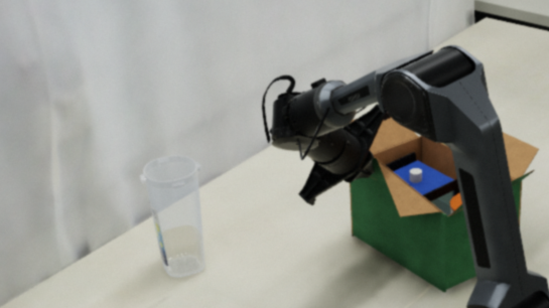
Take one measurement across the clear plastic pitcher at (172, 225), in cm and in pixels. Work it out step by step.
True span ≈ 18.2 cm
Edges: (170, 156), (175, 276)
Span in the image = sqrt((175 - 170)^2 + (276 - 156)^2) = 120 px
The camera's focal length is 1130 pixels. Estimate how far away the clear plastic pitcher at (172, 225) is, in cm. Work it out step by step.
Depth = focal length * true span / span in the image = 1130 * 18.2 / 120 = 171.4 cm
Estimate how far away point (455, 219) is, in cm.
155.8
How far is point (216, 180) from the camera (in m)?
1.955
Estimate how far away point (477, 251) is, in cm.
123.2
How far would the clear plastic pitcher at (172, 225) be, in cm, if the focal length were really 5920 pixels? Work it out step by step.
Depth = focal length * true span / span in the image = 5920 * 18.2 / 120 = 897.9 cm
